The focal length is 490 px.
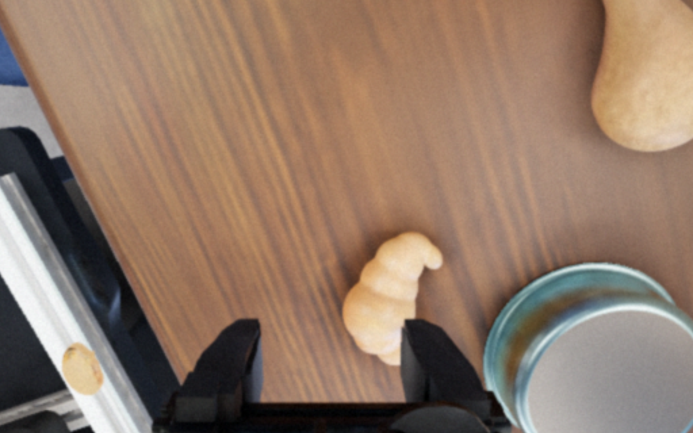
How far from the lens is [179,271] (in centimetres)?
23.2

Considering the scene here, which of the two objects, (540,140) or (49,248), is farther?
(49,248)

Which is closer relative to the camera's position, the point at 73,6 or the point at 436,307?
the point at 73,6

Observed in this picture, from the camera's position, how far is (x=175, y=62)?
0.682ft

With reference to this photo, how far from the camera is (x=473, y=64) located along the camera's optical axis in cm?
21.3

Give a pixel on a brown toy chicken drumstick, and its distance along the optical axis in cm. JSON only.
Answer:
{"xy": [672, 49], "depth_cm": 18.1}

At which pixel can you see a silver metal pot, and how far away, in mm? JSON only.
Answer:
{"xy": [632, 351], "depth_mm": 216}

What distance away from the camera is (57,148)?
2.971ft

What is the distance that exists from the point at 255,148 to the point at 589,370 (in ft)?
0.577

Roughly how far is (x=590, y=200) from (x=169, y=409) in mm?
198

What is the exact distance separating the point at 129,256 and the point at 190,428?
12.5 cm

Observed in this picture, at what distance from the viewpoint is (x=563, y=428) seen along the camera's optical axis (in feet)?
0.739

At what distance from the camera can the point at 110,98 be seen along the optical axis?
21.0 cm

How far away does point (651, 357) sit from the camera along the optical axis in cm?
21.8

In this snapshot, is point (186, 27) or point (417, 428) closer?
point (417, 428)

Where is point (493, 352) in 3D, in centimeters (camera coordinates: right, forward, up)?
(7.2, 24.5, -6.7)

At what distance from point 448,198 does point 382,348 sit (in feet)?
0.244

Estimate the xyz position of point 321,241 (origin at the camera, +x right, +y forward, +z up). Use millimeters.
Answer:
(-12, 231, -12)

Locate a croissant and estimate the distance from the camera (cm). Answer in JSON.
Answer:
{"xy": [385, 318], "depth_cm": 21.2}

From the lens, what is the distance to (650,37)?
0.184 m
